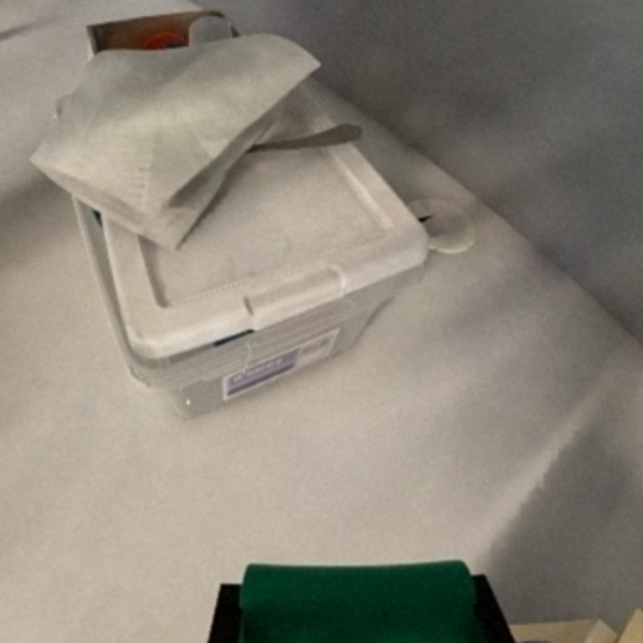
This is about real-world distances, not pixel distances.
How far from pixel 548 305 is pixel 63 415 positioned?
0.463 metres

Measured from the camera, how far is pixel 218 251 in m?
0.297

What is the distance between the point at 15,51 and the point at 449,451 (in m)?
0.962

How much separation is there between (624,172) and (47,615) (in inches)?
23.44

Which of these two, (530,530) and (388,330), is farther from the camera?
(388,330)

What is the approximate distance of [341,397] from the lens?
1.222 feet

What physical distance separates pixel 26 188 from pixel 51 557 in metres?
0.403

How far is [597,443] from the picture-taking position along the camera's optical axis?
370 millimetres

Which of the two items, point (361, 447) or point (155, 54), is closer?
point (155, 54)

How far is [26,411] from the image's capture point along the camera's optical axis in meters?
0.322

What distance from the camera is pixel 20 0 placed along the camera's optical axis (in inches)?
32.95

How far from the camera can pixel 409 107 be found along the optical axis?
1.808 feet

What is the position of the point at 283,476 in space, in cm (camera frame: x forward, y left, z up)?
(33.0, 2.7, -11.2)

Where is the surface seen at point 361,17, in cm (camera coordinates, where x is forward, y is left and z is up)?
(52.8, -5.5, 39.6)

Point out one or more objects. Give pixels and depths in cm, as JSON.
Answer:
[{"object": "metal utensil", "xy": [319, 139], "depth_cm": 35.4}, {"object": "clear plastic box", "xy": [263, 361], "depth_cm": 31.7}, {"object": "folded sheet", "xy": [105, 146], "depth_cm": 26.9}, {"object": "green cylinder block", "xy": [289, 595], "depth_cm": 10.7}, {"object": "white plastic lid", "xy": [265, 233], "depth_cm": 30.8}]

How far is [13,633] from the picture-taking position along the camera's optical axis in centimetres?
22.8

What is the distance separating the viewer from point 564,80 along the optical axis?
0.372m

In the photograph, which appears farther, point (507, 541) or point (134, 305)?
point (507, 541)
